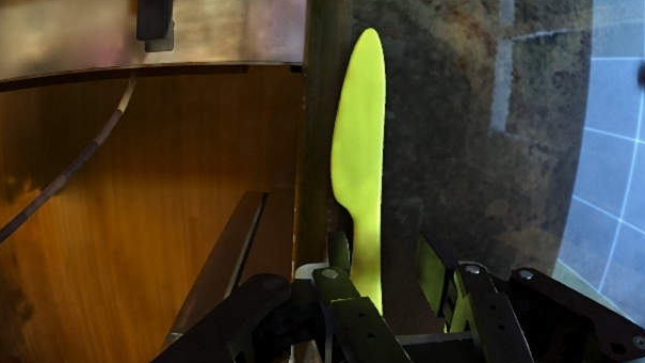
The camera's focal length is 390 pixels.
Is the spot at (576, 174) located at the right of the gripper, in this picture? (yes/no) yes
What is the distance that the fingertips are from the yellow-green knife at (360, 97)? 6.6 cm
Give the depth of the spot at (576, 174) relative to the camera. 17.2 cm
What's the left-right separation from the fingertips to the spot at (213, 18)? left 8.4 cm
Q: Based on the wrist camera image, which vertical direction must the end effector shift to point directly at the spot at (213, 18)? up
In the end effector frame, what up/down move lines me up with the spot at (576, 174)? up 3.3 cm
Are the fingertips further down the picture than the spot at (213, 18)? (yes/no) yes
